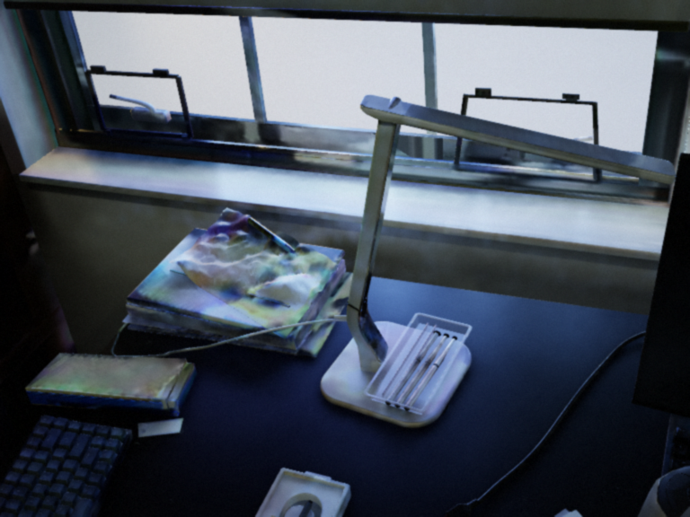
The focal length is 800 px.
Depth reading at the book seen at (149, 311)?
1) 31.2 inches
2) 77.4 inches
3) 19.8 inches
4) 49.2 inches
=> 4)
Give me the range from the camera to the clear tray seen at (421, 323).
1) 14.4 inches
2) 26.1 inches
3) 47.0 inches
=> 3)
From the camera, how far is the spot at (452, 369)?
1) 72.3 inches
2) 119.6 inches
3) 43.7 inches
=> 3)
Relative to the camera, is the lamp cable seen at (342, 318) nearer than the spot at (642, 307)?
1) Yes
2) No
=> 1)
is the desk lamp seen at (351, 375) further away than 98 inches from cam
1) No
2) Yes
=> 1)
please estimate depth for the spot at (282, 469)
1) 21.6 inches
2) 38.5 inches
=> 2)
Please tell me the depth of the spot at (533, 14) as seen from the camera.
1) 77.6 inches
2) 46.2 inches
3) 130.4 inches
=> 2)
